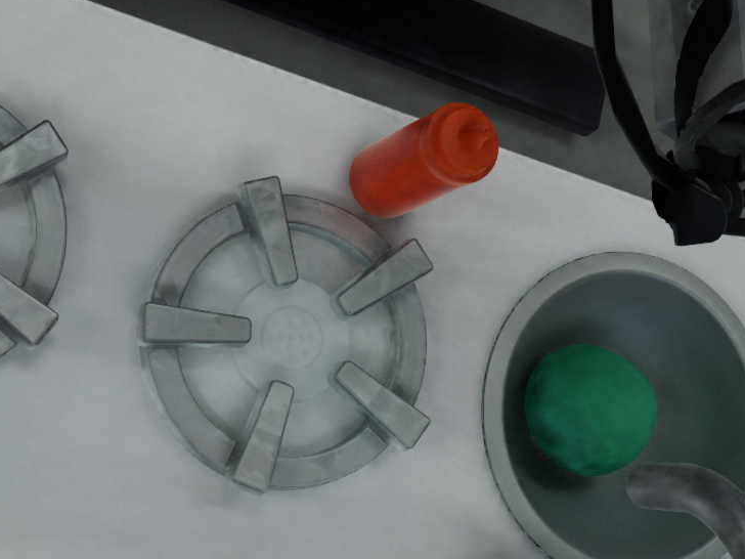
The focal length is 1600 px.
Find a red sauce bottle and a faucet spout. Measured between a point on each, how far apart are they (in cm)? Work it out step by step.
Red sauce bottle: at (427, 171), depth ≈ 67.8 cm
Faucet spout: at (695, 498), depth ≈ 63.1 cm
Gap in the image plane ≈ 16.9 cm
Depth gap = 67.8 − 63.1 = 4.7 cm
Distance = √(gap in the image plane² + depth gap²) = √(16.9² + 4.7²) = 17.5 cm
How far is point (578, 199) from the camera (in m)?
0.80
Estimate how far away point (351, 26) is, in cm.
122.3
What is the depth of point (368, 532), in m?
0.72
